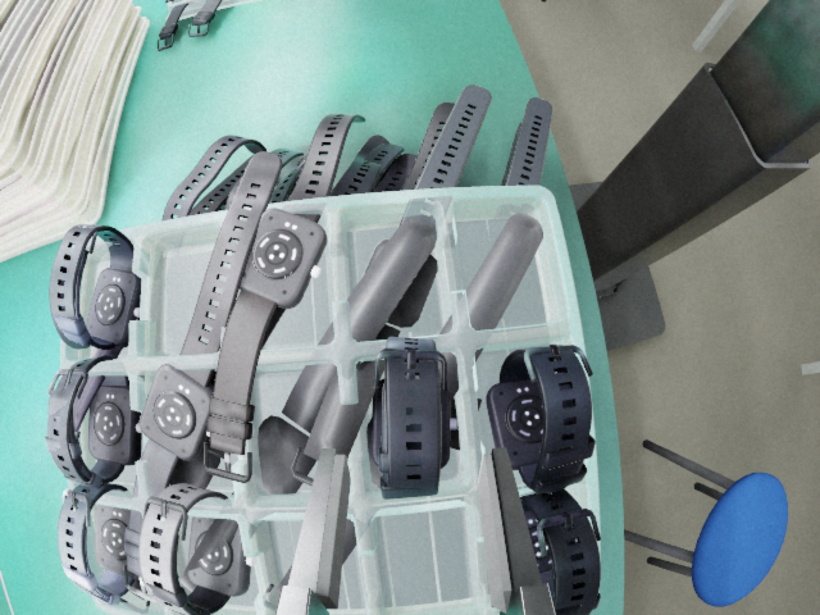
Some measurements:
(1) I want to know how far the watch at (265, 173) is from the camera. Roughly is fine. Reply in plain English.
Solution: About 19 centimetres from the camera.
(2) What is the separation between the fingertips and pixel (18, 322)? Roughly is fine. Reply in plain English.
Solution: I'd put it at 43 centimetres.
(3) What's the left-right separation from the fingertips to the watch at (265, 173)? Roughly is fine. Reply in plain English.
Solution: Best guess: 8 centimetres left.
